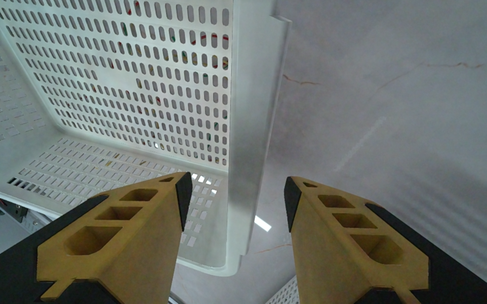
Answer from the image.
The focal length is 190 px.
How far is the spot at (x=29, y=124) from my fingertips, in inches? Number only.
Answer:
12.8
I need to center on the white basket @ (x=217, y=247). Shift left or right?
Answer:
left
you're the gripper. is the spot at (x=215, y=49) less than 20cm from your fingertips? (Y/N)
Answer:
Y
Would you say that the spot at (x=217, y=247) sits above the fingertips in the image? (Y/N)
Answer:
N
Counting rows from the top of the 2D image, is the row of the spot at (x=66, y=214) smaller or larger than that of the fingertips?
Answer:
larger
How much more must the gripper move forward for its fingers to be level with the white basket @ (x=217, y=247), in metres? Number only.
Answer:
0.018
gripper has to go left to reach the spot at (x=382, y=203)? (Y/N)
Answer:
N
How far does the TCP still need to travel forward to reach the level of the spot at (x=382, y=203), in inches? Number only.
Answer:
3.7
